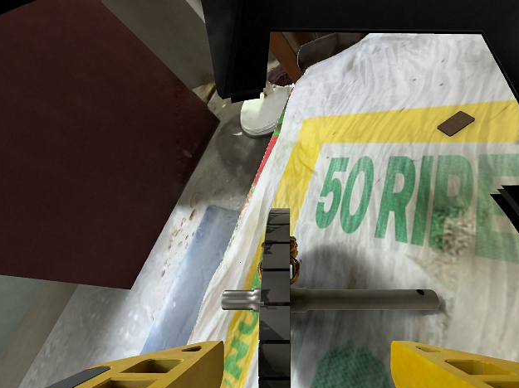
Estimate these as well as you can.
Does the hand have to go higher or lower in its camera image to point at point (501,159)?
Direction: up.

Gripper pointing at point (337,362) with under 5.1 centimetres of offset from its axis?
no

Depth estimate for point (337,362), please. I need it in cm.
16.6 centimetres or so.

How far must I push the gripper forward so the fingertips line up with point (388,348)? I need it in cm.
7.1 centimetres more.

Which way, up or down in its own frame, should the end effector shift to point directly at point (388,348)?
Move the gripper down.

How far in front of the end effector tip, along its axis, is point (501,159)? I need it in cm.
Roughly 9.1 centimetres.

